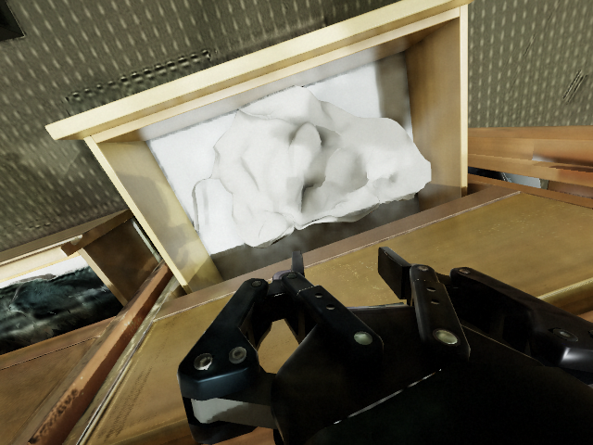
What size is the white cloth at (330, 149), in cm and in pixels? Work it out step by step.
Real span ≈ 38.3 cm
Opposite edges: (227, 191), (398, 123)
Span in pixels = sqrt((398 - 227)^2 + (191 - 123)^2) = 184 px
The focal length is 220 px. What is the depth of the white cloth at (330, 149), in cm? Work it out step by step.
Depth = focal length * real span / span in pixels = 220 * 38.3 / 184 = 45.8 cm
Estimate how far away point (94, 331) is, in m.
0.357
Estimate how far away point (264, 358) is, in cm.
22.8
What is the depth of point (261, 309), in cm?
11.0
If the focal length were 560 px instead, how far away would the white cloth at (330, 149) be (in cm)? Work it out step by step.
Depth = focal length * real span / span in pixels = 560 * 38.3 / 184 = 116.6 cm
